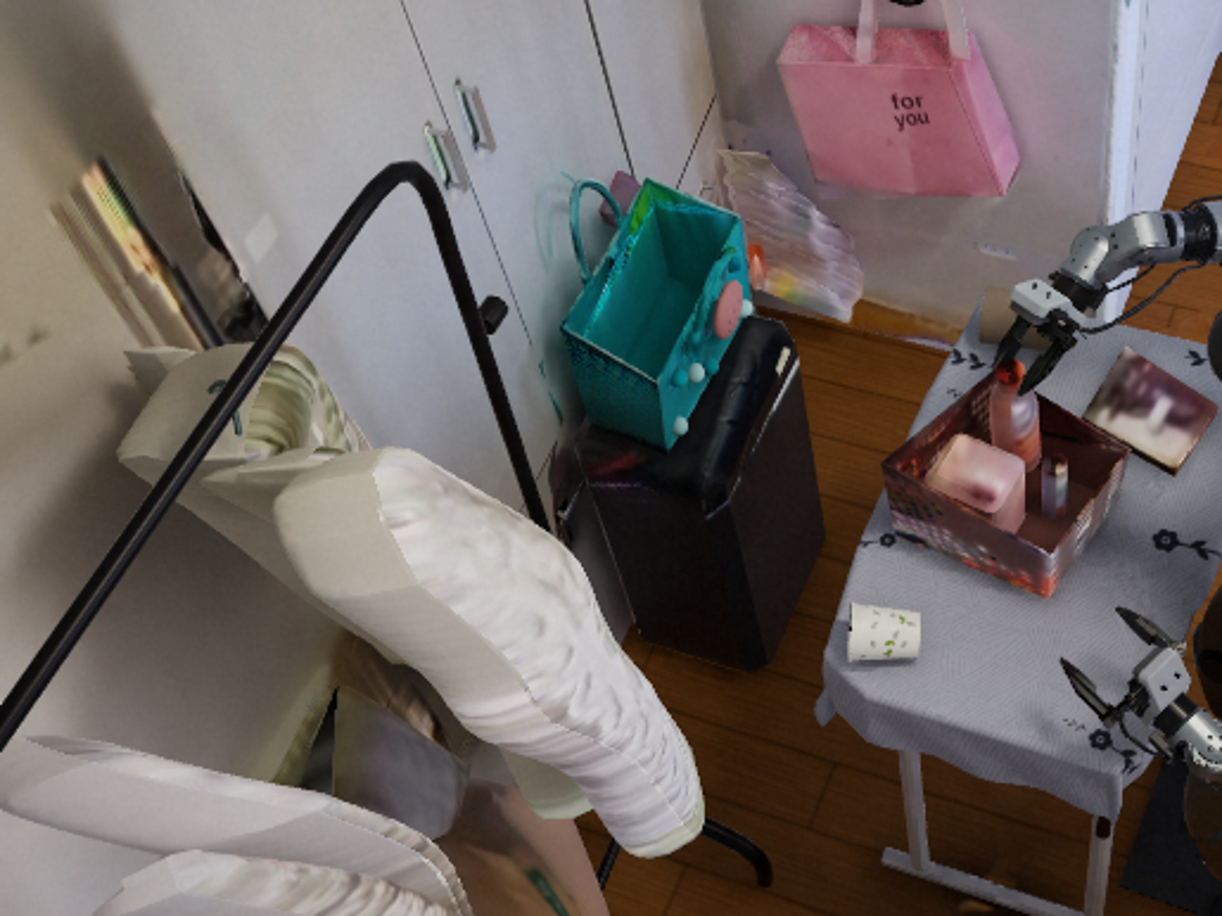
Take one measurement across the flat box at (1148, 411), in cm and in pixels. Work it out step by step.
True span ≈ 14.5 cm
Opposite edges: (1103, 382), (1197, 443)
Apparent span = √((1197 - 1103)² + (443 - 382)²) = 112 px
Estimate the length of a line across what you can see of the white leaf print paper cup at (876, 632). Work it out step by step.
True span ≈ 8.2 cm
Opposite edges: (849, 632), (920, 632)
Apparent span = 920 - 849 = 71 px
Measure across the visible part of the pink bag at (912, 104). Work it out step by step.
True span ≈ 32.4 cm
Opposite edges: (802, 140), (991, 79)
Apparent span = √((991 - 802)² + (140 - 79)²) = 199 px
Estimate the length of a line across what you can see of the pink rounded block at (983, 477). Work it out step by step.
True span ≈ 12.1 cm
Opposite edges: (940, 453), (1024, 500)
Apparent span = √((1024 - 940)² + (500 - 453)²) = 96 px
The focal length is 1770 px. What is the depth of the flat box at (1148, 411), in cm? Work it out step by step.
Depth = focal length · true span / apparent span = 1770 · 14.5 / 112 = 229.2 cm
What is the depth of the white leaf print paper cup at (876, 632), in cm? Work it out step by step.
Depth = focal length · true span / apparent span = 1770 · 8.2 / 71 = 204.4 cm
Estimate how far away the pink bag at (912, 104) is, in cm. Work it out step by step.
Depth = focal length · true span / apparent span = 1770 · 32.4 / 199 = 288.2 cm
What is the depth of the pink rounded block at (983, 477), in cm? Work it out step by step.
Depth = focal length · true span / apparent span = 1770 · 12.1 / 96 = 223.1 cm
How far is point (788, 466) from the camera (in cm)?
274.9
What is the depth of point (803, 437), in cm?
278.2
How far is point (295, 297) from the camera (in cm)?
141.4
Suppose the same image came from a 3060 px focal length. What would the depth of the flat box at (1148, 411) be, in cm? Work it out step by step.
Depth = focal length · true span / apparent span = 3060 · 14.5 / 112 = 396.2 cm
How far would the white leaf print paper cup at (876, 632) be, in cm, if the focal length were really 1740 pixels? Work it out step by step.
Depth = focal length · true span / apparent span = 1740 · 8.2 / 71 = 201.0 cm
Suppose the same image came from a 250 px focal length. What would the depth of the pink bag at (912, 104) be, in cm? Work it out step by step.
Depth = focal length · true span / apparent span = 250 · 32.4 / 199 = 40.7 cm
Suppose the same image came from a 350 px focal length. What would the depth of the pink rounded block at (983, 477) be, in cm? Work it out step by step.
Depth = focal length · true span / apparent span = 350 · 12.1 / 96 = 44.1 cm
